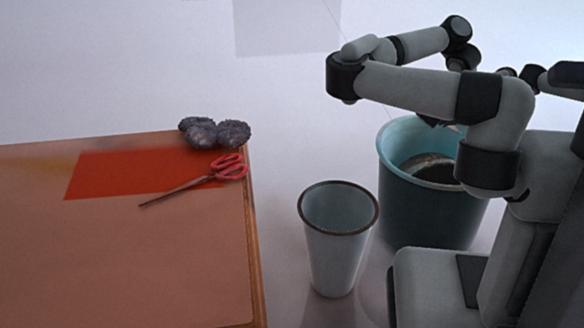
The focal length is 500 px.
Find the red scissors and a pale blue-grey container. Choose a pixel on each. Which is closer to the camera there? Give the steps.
Red scissors: pixel (172, 191), depth ≈ 96.4 cm
Pale blue-grey container: pixel (352, 208), depth ≈ 128.9 cm
Comparison: 96.4 < 128.9
Answer: red scissors
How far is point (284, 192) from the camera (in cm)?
166.0
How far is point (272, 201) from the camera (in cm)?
162.1
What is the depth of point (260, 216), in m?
1.565
